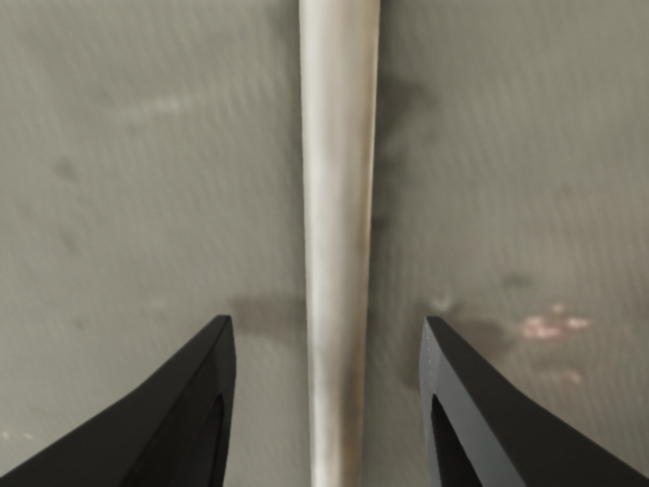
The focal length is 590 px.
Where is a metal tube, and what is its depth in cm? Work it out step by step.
Pixel: (338, 221)
Endpoints: (305, 243), (370, 243)
Apparent size = 370 - 305 = 65 px
True size ≈ 1.3 cm
Depth = focal length × true size / apparent size = 590 × 1.3 / 65 = 11.8 cm
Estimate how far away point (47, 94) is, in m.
0.117
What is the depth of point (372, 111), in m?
0.101
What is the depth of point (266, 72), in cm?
11.4
